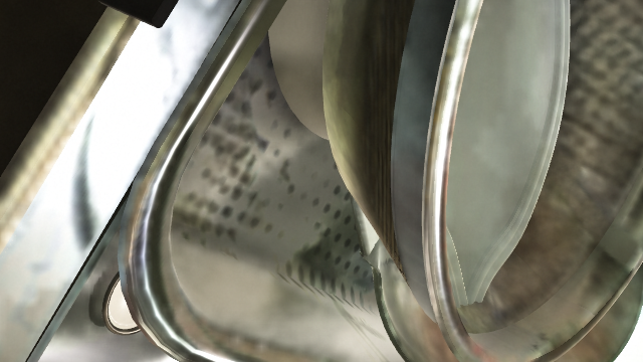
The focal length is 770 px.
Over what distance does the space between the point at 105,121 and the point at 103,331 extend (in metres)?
0.24

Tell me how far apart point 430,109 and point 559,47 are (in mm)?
146

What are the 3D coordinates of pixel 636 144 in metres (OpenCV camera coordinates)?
(0.115, -0.013, 0.282)

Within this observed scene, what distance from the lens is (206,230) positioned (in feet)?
0.80

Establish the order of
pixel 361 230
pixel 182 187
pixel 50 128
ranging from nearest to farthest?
1. pixel 50 128
2. pixel 182 187
3. pixel 361 230

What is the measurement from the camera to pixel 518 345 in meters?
0.22

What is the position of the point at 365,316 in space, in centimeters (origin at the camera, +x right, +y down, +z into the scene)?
(1.8, 5.5, 31.5)

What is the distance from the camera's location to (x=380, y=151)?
160 millimetres

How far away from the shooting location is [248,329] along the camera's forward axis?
0.20m

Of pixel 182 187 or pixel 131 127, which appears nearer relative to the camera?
pixel 131 127

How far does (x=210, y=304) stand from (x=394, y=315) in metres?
0.09

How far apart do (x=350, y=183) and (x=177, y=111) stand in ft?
0.17

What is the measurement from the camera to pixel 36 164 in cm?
14.8

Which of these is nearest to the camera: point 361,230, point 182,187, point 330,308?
point 182,187

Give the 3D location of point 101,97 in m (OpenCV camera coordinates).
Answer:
(-0.043, -0.017, 0.152)

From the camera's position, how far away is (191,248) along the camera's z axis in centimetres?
23.3

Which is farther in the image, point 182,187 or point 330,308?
point 330,308

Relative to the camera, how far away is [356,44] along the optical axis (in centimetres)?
16.8

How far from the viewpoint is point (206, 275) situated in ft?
0.73

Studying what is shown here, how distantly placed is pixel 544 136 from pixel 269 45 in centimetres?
10.1

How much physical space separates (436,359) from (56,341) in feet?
0.59

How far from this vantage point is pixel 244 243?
10.18 inches
